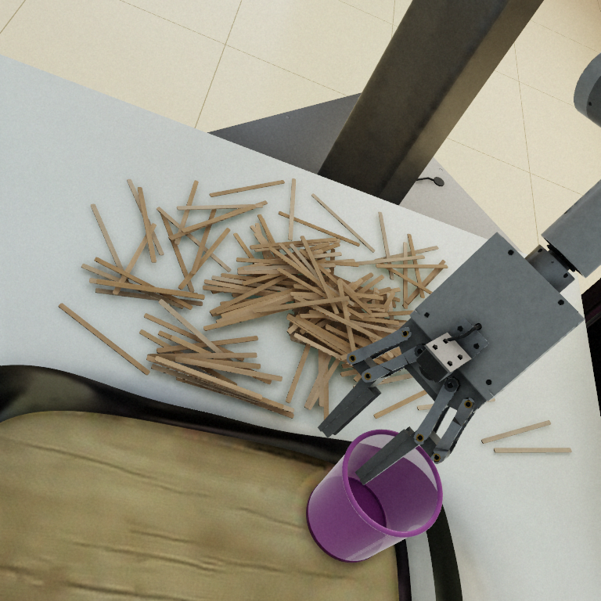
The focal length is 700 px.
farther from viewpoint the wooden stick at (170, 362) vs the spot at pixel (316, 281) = spot at pixel (316, 281)
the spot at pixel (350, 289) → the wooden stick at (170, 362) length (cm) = 23.4
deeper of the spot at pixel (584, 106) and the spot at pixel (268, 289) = spot at pixel (268, 289)
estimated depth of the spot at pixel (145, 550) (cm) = 56.7
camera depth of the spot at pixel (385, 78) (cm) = 120.7
